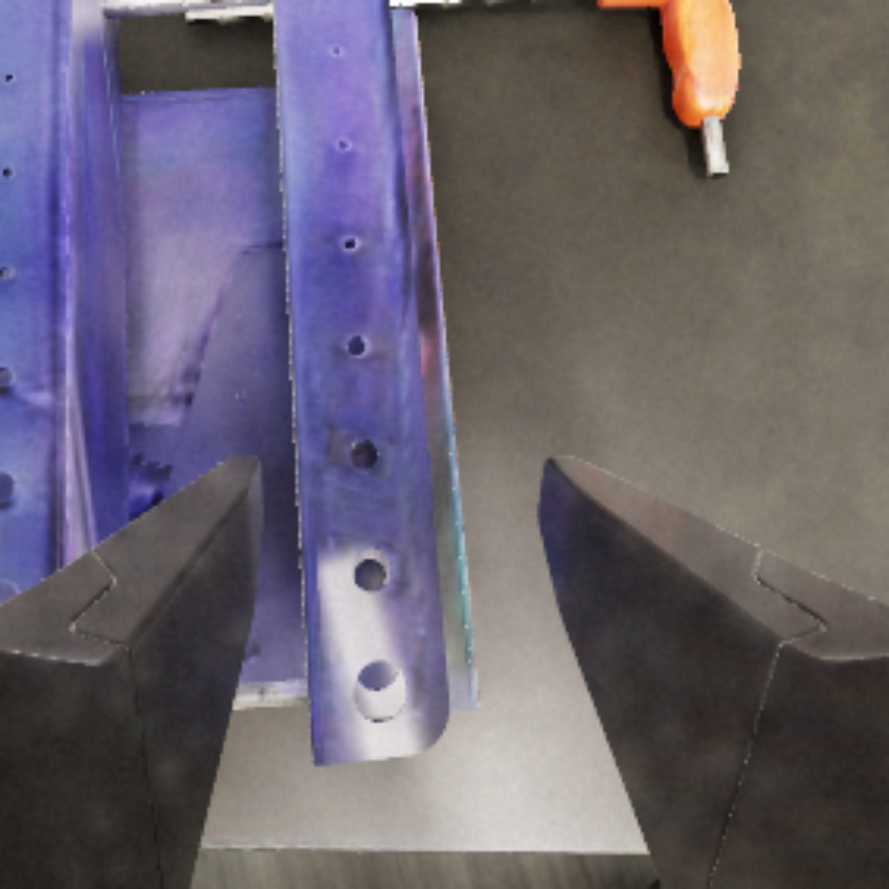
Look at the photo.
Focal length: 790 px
Quick one: is the blue channel at (271, 271) leftward of the tool tip? (yes/no)
Yes.
Going by the picture from the wrist, should the gripper shift up or shift down to point at the surface at (227, 790)?
Down.
How long is a straight line from the fingertips to the surface at (39, 548)?
7.7 centimeters.
would 10 centimeters of forward travel leave the gripper short of the surface at (749, 281)
(yes/no)
Yes.
My fingers vs the surface at (227, 790): how far apart, left to right?
Left 4.0 centimeters.
Left or right: where is the surface at (749, 281) relative to the jaws?
Right.
What forward distance along the gripper's axis separates the fingertips from the surface at (227, 790)?
5.9 centimeters.
Along the line the hand is pointing, how far ahead of the fingertips does the blue channel at (271, 271) lie?
14.4 centimeters.
